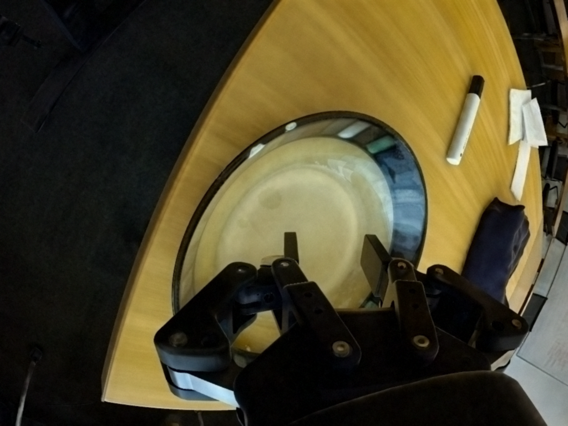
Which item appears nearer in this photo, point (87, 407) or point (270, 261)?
point (270, 261)

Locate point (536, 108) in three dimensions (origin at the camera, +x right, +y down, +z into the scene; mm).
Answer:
(601, -249, 447)

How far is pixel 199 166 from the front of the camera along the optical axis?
173 mm

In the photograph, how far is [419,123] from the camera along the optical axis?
0.269m

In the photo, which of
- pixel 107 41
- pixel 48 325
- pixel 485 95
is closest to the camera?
pixel 485 95

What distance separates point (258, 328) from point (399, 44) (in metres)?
0.288

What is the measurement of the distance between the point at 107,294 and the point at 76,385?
543mm

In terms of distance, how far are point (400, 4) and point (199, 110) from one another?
2.432ft

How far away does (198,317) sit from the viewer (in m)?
0.085

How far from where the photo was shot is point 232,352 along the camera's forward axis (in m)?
0.176

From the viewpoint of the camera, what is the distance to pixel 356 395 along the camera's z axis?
2.42 inches

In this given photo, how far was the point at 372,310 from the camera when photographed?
9.6 cm

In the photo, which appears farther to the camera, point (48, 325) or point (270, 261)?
point (48, 325)

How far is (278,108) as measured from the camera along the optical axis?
0.188m

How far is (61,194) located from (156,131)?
0.368 metres

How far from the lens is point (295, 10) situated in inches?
6.66

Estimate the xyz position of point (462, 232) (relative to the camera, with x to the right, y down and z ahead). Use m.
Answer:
(0.296, 0.032, 0.403)

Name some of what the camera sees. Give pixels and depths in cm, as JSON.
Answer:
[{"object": "white marker", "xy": [470, 110], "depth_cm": 29.6}, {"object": "dark blue jacket", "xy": [490, 248], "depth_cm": 41.1}, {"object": "paper towel", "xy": [517, 100], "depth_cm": 40.8}]
